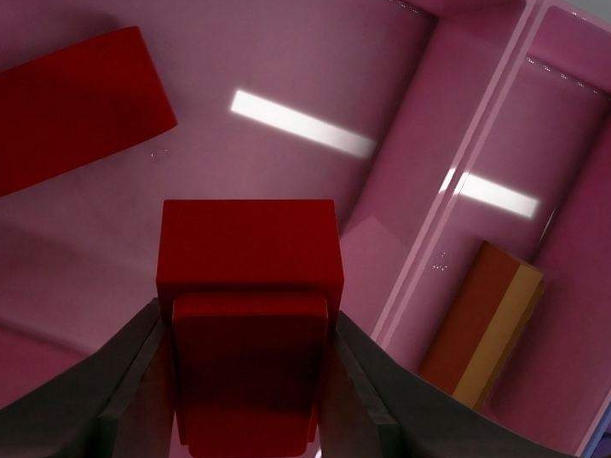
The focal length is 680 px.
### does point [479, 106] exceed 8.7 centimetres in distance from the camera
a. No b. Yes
b.

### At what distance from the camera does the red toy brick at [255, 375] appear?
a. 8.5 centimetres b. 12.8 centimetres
b.

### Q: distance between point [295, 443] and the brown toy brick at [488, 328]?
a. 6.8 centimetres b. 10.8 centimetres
b.

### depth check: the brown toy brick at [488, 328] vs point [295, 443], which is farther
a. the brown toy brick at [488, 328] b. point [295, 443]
a.

